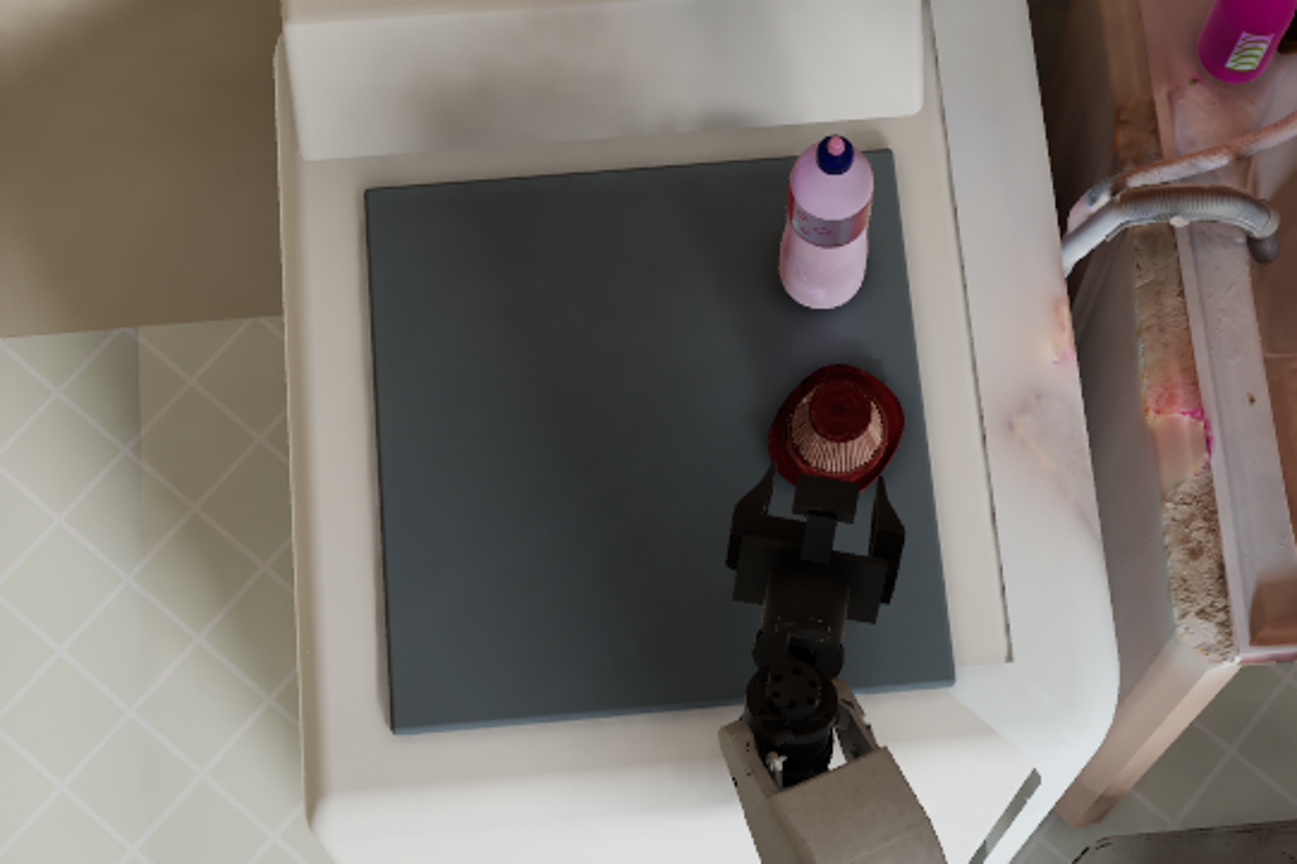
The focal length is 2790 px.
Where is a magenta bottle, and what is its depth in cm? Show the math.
Location: (1262, 17)
Opposite edges: (1213, 7), (1280, 40)
Span in the image = sqrt((1280 - 1213)**2 + (40 - 7)**2) = 75 px
Actual span ~ 6.3 cm
Depth = focal length * actual span / span in the image = 2790 * 6.3 / 75 = 234.4 cm
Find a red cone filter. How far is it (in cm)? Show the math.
Location: (829, 403)
Opposite edges: (786, 399), (886, 466)
Span in the image = sqrt((886 - 786)**2 + (466 - 399)**2) = 120 px
Actual span ~ 9.2 cm
Depth = focal length * actual span / span in the image = 2790 * 9.2 / 120 = 213.9 cm
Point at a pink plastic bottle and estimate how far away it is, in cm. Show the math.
Location: (824, 264)
Opposite edges: (787, 221), (865, 230)
Span in the image = sqrt((865 - 787)**2 + (230 - 221)**2) = 79 px
Actual span ~ 5.7 cm
Depth = focal length * actual span / span in the image = 2790 * 5.7 / 79 = 201.3 cm
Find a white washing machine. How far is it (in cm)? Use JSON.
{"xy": [379, 39], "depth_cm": 216.9}
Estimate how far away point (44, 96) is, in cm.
259.6
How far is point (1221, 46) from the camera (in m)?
2.37
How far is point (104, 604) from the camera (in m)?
3.10
